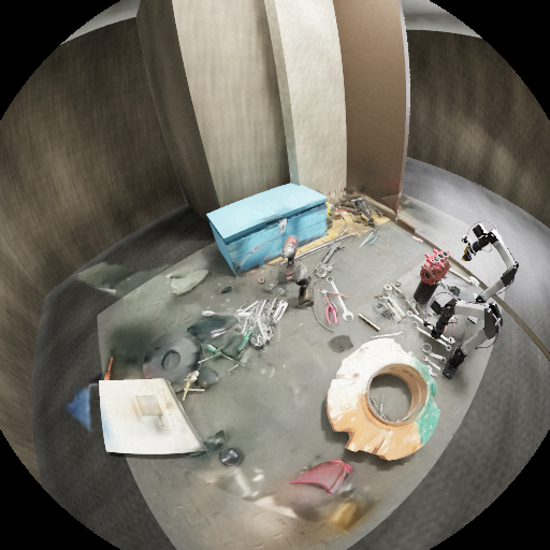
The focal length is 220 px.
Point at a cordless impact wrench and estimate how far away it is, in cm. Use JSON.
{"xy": [290, 243], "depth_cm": 125.5}
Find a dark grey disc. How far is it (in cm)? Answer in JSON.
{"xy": [155, 363], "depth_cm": 106.0}
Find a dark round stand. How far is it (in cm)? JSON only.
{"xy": [424, 298], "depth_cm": 109.4}
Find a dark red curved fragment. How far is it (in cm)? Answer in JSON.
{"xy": [331, 482], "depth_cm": 56.3}
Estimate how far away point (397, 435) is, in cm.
58.1
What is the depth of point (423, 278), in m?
1.004
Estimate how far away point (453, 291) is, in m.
1.136
